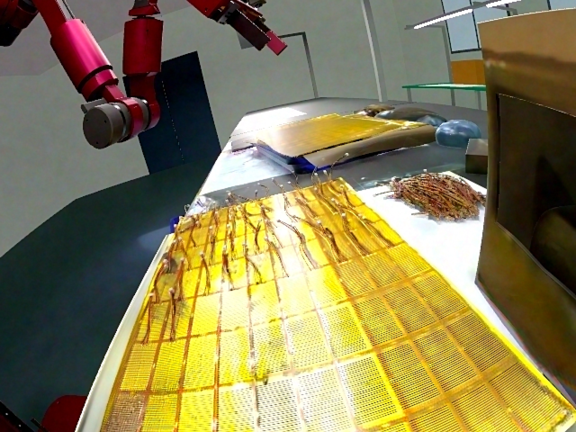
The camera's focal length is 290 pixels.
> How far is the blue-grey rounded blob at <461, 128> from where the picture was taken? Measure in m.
Roughly 0.481 m.
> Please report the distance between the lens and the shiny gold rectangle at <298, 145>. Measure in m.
That's 0.520 m.
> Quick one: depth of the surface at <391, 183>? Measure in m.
It's about 0.373 m away.
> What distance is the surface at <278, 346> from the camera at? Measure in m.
Maybe 0.175 m.
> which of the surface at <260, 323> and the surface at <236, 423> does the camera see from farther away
It would be the surface at <260, 323>.
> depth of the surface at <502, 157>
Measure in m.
It's roughly 0.141 m from the lens.
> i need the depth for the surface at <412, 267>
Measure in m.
Close to 0.215 m.
